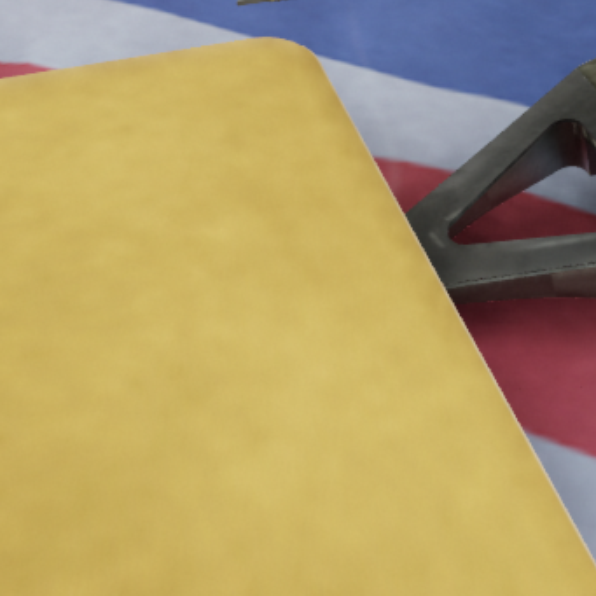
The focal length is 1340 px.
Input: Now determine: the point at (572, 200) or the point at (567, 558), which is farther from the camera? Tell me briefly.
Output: I think the point at (572, 200).
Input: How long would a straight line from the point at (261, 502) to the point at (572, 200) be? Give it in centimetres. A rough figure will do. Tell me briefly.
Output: Approximately 14 centimetres.
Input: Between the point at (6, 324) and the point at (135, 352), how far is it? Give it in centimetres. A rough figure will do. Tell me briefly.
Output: Estimated: 2 centimetres.
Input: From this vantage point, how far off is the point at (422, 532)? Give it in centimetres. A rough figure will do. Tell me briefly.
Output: Estimated at 20 centimetres.
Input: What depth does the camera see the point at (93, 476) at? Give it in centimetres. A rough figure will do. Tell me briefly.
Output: It's roughly 20 centimetres from the lens.
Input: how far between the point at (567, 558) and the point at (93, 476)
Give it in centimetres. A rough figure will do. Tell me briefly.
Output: Close to 7 centimetres.
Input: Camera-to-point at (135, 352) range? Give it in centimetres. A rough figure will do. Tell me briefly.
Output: About 22 centimetres.
